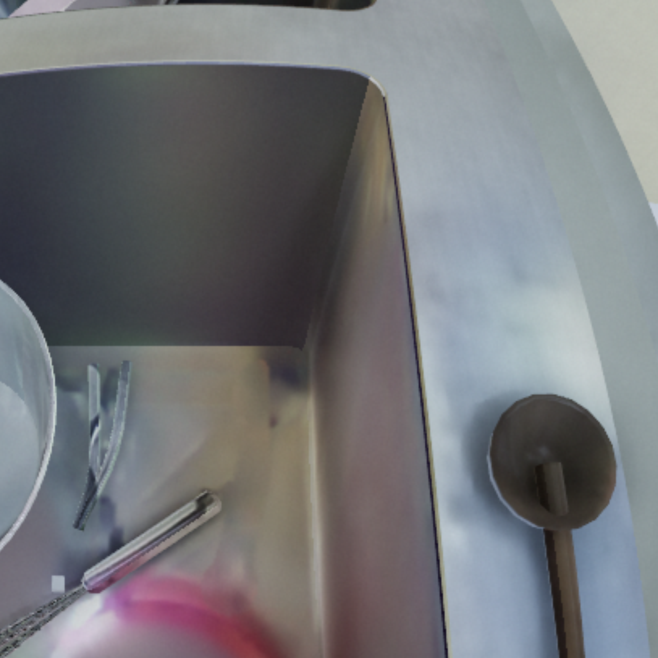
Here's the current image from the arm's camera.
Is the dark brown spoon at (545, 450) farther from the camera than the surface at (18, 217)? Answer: no
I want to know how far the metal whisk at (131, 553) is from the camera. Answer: approximately 0.408 m
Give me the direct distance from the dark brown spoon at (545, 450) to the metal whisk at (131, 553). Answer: approximately 0.336 m
